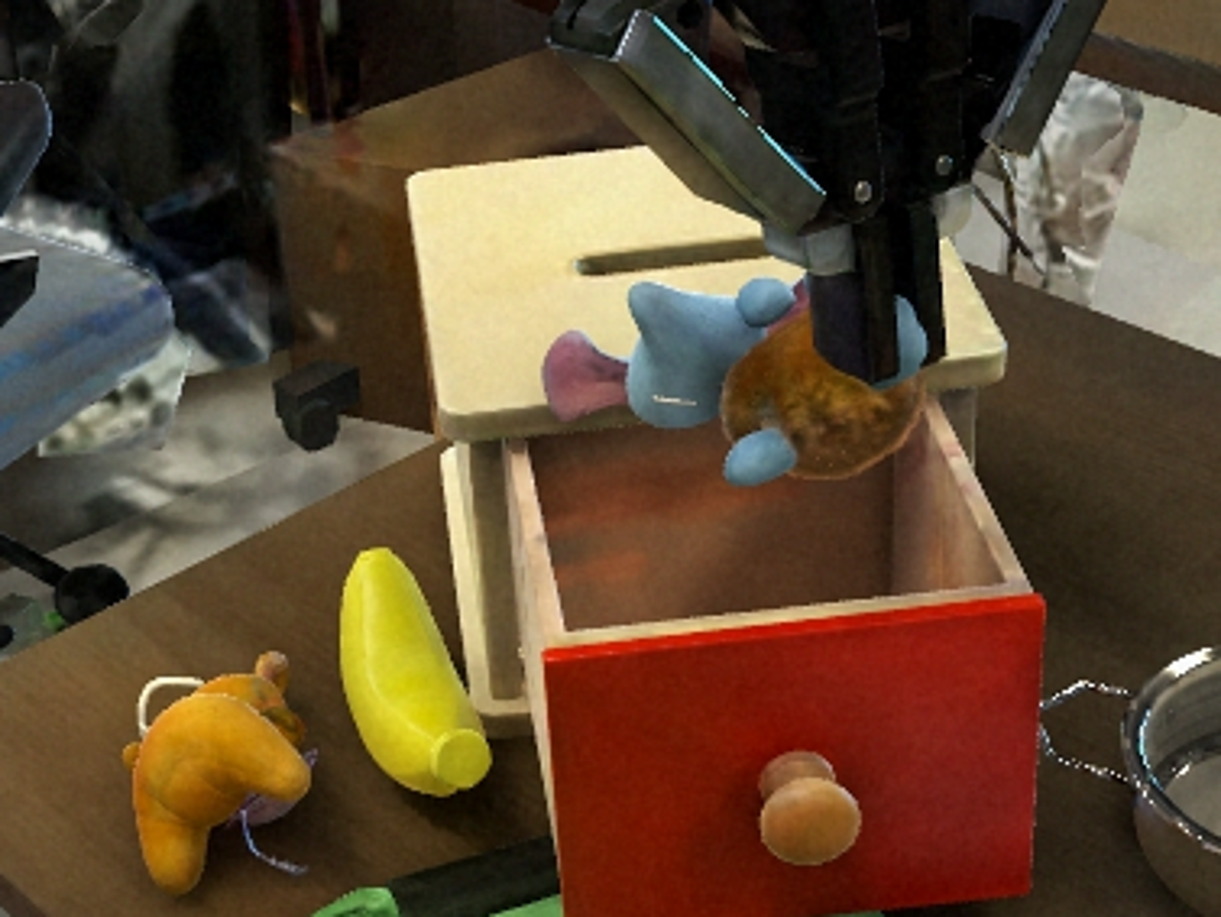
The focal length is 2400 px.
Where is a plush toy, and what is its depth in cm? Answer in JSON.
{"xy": [665, 387], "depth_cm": 56.3}
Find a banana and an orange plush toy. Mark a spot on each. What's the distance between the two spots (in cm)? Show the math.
Banana: pixel (422, 750), depth ≈ 63.8 cm
Orange plush toy: pixel (179, 798), depth ≈ 63.1 cm
Gap in the image plane ≈ 6.5 cm
Depth gap = 63.8 − 63.1 = 0.7 cm
Total distance = √(gap in the image plane² + depth gap²) = √(6.5² + 0.7²) = 6.5 cm
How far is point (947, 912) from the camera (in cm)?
60.8
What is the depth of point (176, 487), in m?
2.139
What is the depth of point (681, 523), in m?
0.678
